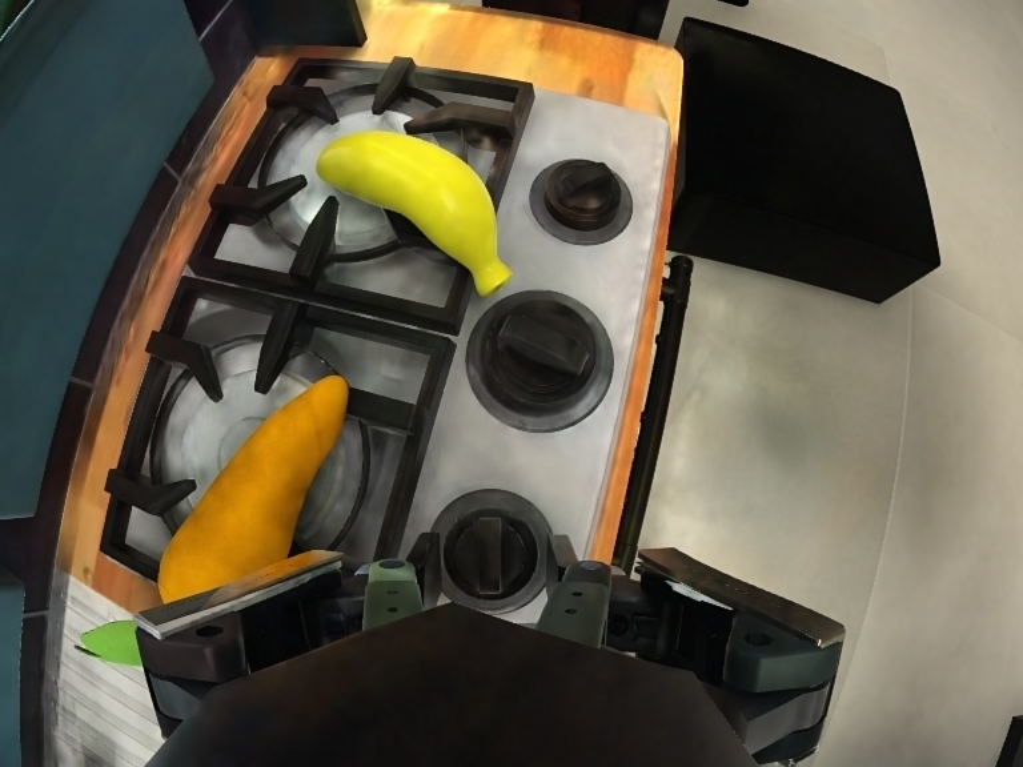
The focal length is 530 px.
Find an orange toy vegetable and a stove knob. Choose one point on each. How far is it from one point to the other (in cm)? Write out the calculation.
Orange toy vegetable: at (271, 465), depth: about 16.0 cm
Stove knob: at (485, 567), depth: about 17.6 cm
Offset across the image: about 7.9 cm
Depth offset = 17.6 - 16.0 = 1.6 cm
Distance = sqrt(offset across the image^2 + depth offset^2) = sqrt(7.9^2 + 1.6^2) = 8.1 cm
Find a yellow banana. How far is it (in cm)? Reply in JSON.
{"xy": [410, 172], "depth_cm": 17.6}
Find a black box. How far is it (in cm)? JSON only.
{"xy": [849, 219], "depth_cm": 67.8}
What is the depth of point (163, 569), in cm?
14.6
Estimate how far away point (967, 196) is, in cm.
92.6
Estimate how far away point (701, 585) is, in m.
0.11
